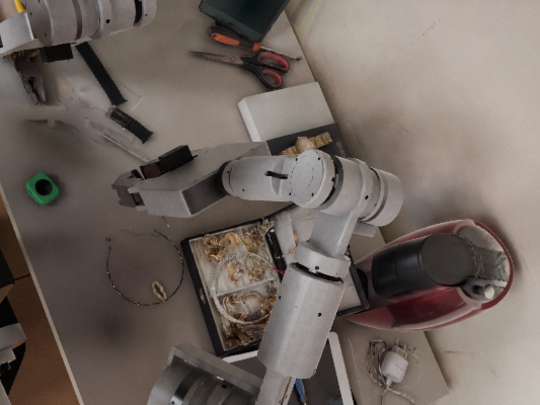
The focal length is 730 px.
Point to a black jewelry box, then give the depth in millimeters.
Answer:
(197, 269), 1213 millimeters

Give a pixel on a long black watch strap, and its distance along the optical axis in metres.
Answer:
[84, 50], 1.264 metres

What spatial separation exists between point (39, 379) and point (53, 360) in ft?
0.178

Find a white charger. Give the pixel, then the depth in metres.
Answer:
(390, 367), 1.327 metres

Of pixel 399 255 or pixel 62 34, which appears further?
pixel 399 255

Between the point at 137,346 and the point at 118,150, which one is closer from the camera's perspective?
the point at 137,346

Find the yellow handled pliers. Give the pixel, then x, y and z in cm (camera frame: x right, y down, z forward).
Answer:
(21, 67), at (-40.6, -22.1, 119.0)

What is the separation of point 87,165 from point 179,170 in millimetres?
268

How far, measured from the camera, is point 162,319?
1.192 metres

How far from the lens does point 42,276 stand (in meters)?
1.128

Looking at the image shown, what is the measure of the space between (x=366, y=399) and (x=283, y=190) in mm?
625

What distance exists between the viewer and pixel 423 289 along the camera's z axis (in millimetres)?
1120

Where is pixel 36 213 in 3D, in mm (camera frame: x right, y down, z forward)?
(-369, 17, 1152)

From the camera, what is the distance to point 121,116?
125.8 centimetres

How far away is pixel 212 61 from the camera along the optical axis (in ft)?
4.519

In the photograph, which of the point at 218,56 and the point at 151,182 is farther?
the point at 218,56

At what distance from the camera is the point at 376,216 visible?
84.7cm

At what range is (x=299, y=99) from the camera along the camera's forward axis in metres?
1.404

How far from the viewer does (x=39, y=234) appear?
45.04 inches

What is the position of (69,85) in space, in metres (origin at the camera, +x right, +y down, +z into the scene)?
(-0.341, -0.199, 1.237)

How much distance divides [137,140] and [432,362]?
2.290ft
